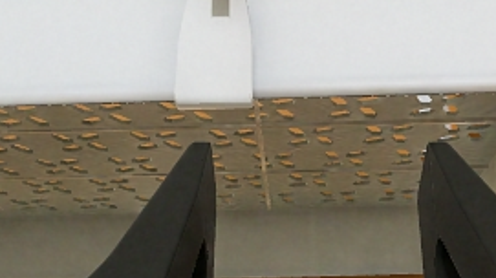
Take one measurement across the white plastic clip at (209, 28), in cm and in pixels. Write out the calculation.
True span ≈ 1.6 cm
Endpoints: (181, 28), (250, 28)
Apparent span = 250 - 181 = 69 px
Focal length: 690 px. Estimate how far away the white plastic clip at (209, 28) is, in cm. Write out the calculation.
Distance from the camera = focal length × true span / apparent span = 690 × 1.6 / 69 = 16.0 cm
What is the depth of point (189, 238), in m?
0.09
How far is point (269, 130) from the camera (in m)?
0.24
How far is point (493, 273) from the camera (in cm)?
7.7
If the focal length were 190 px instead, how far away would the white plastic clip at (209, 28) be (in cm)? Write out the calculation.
Distance from the camera = focal length × true span / apparent span = 190 × 1.6 / 69 = 4.4 cm
